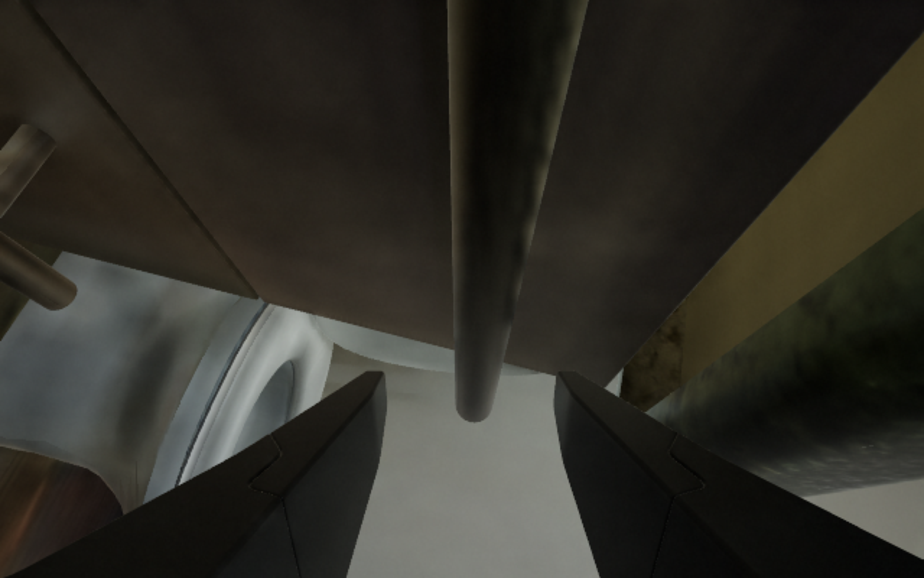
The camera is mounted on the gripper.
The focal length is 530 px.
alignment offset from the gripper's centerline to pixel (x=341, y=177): left: 0.028 m, up: 0.042 m
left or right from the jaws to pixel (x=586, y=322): right
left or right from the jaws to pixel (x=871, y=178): right
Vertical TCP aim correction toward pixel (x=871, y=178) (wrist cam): up
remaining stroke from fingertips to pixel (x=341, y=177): 0.017 m
